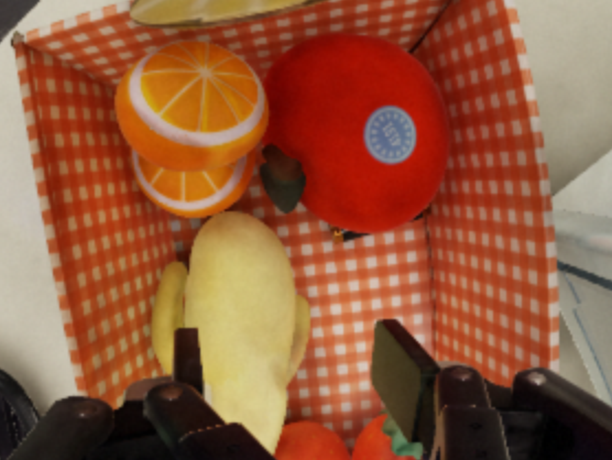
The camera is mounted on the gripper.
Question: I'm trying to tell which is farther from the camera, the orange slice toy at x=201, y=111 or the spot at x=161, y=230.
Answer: the spot at x=161, y=230

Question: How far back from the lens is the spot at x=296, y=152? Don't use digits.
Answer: two hundred twenty-three millimetres

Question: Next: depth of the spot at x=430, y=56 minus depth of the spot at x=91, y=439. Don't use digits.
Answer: one hundred forty millimetres

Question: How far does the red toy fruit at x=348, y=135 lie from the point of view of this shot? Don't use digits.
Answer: two hundred millimetres

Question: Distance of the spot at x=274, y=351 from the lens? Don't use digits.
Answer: two hundred forty-four millimetres

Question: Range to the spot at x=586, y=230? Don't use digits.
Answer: one hundred ninety-five millimetres

